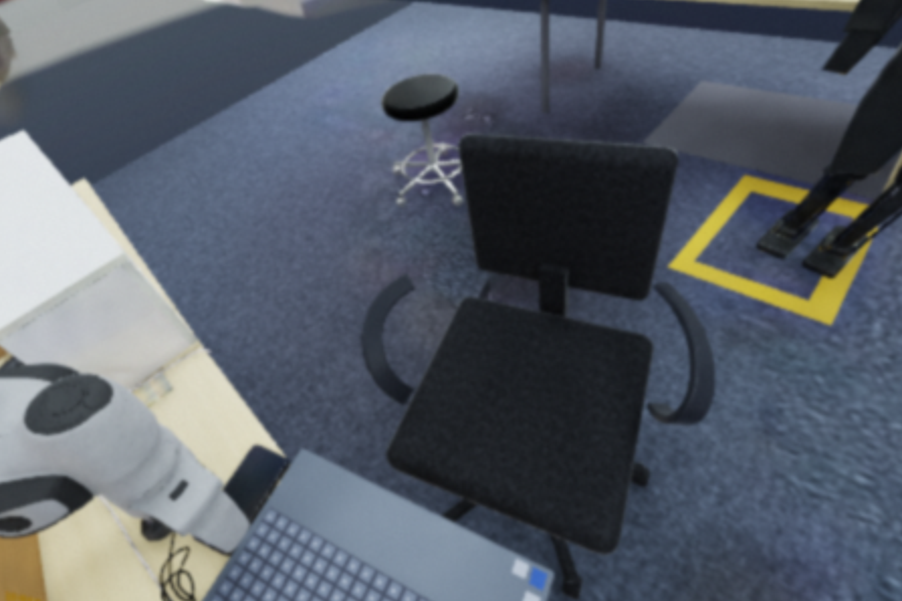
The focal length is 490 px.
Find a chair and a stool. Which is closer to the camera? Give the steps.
Chair: at (541, 428), depth ≈ 96.9 cm
Stool: at (408, 97), depth ≈ 205.8 cm
Comparison: 96.9 < 205.8
Answer: chair
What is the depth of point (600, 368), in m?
1.035
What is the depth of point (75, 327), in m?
0.776
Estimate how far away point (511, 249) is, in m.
1.110
